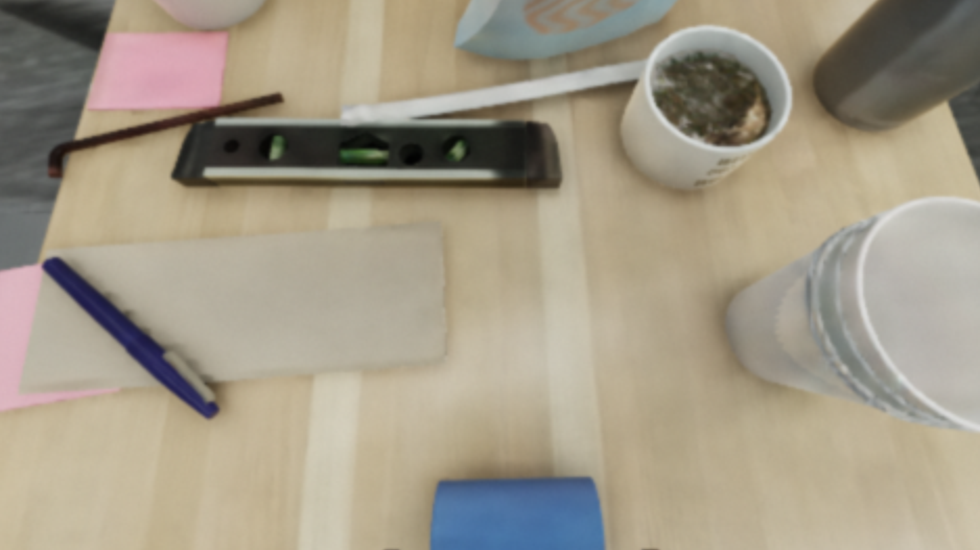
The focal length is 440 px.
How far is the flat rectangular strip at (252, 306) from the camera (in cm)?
25.2
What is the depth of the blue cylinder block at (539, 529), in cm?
19.1
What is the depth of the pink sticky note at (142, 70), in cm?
30.1
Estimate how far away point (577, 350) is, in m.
0.253
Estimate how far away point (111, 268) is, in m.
0.262
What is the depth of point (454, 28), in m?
0.322
